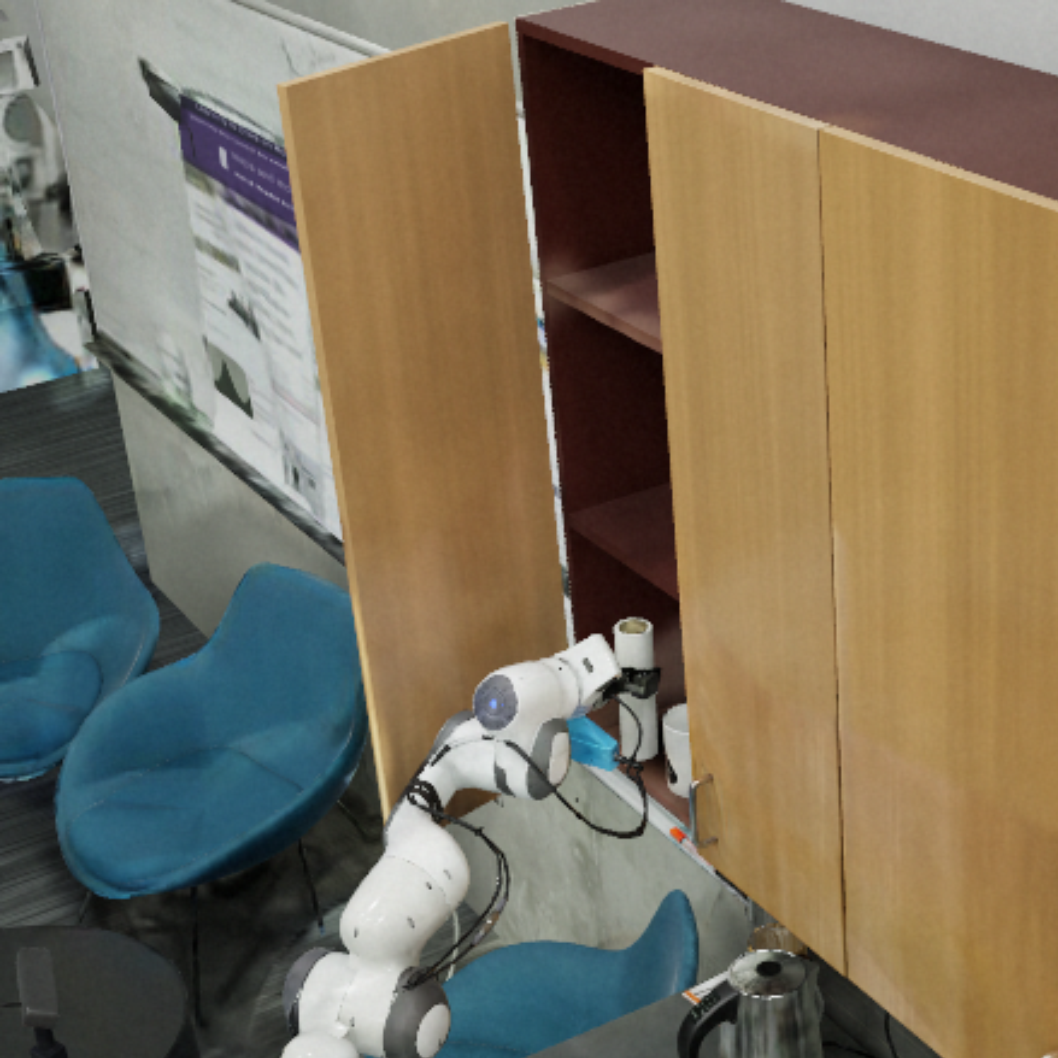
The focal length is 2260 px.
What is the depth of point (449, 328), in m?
2.877
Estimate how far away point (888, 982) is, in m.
2.678
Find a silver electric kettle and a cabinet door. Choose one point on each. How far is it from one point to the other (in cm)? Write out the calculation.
Silver electric kettle: at (789, 1056), depth ≈ 321.9 cm
Cabinet door: at (1020, 683), depth ≈ 225.4 cm
Difference across the image ≈ 58.3 cm
Depth difference = 321.9 - 225.4 = 96.5 cm
Straight-line distance = sqrt(difference across the image^2 + depth difference^2) = sqrt(58.3^2 + 96.5^2) = 112.7 cm
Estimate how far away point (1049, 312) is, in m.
2.040
